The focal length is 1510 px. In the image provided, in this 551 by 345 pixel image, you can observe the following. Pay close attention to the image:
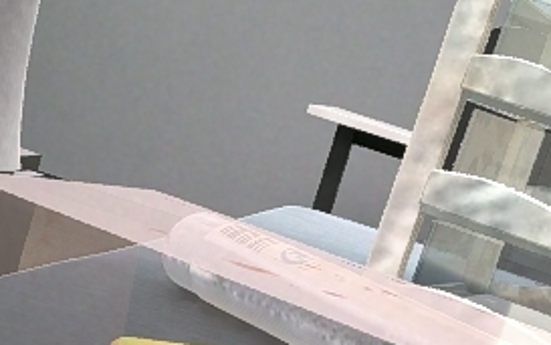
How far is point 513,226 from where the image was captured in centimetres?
73.3

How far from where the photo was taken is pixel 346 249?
1050mm

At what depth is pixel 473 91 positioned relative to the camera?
745 millimetres

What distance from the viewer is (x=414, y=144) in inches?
29.77

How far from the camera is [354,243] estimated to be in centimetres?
110.5

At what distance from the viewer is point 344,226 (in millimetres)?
1202
